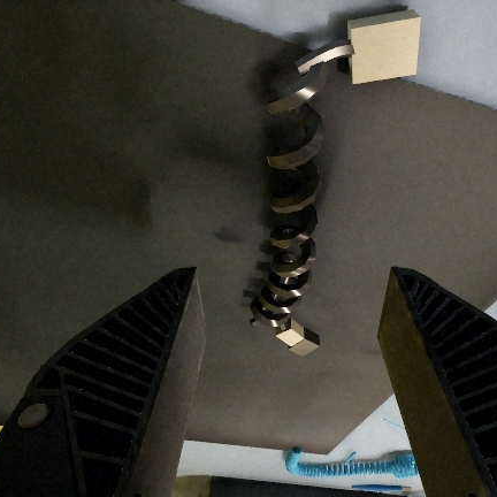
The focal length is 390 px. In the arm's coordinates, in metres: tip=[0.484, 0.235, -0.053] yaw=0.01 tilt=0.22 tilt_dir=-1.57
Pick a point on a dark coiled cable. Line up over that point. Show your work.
Dark coiled cable: pixel (388, 41)
Where the gripper would land: (274, 241)
Gap right in the image: about 0.028 m
Gap up in the image: about 0.061 m
Image right, in the arm's axes = (cos(yaw), sin(yaw)) = (cos(0.01), sin(0.01)) = (1.000, 0.010)
Image up, in the arm's axes = (-sin(yaw), cos(yaw)) = (-0.010, 1.000)
Move = gap right * image right + gap up * image up = 0.028 * (1.000, 0.010) + 0.061 * (-0.010, 1.000) = (0.027, 0.061) m
New position = tip + move = (0.484, 0.235) + (0.027, 0.061) = (0.511, 0.296) m
Distance to move = sqrt(0.027^2 + 0.061^2) = 0.067 m
Lined up before the move (within 0.02 m)? 0.067 >= 0.02, so no
